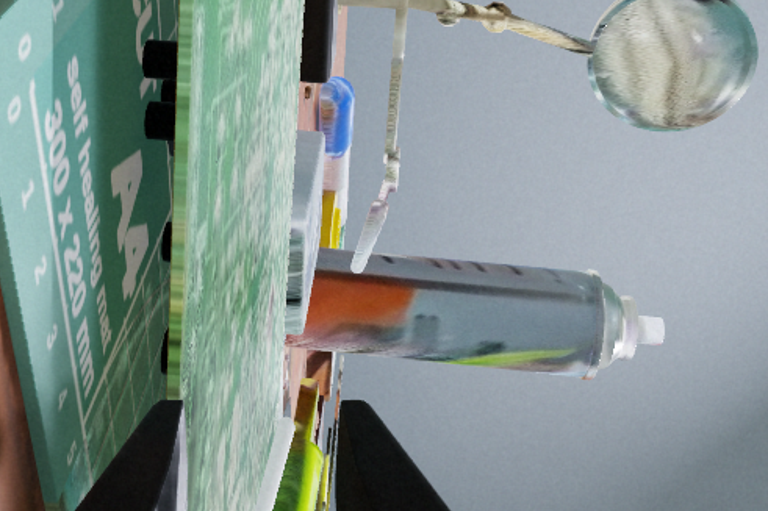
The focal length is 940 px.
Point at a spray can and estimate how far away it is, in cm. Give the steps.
Position in the image: (504, 299)
Endpoints: (471, 365), (482, 262)
Apparent span = √((482 - 471)² + (365 - 262)²) = 104 px
Actual span ≈ 4.4 cm
Depth = focal length · actual span / apparent span = 940 · 4.4 / 104 = 39.8 cm
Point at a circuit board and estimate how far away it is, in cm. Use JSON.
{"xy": [261, 19], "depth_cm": 16.0}
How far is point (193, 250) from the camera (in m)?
0.117
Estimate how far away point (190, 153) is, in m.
0.110
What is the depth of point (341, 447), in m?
0.104
